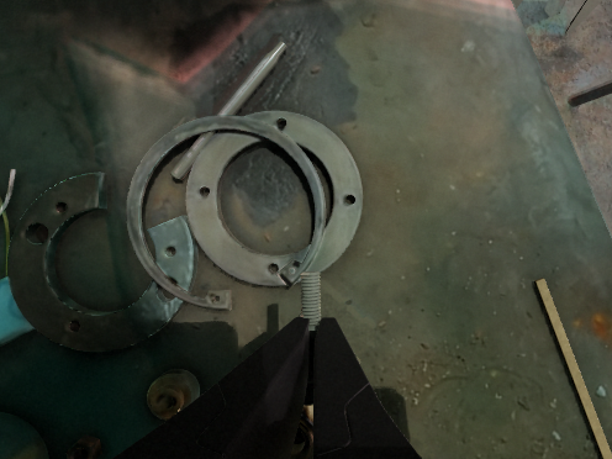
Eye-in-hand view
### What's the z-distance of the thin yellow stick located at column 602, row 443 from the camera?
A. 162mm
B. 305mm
A

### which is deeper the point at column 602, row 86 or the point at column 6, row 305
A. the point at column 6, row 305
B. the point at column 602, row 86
B

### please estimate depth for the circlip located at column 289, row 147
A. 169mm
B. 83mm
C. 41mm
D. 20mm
A

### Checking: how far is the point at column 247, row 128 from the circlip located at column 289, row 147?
21mm.

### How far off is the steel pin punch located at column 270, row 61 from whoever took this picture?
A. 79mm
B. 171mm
B

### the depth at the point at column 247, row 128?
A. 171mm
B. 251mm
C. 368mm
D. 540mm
A

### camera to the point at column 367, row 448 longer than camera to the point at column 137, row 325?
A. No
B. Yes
A

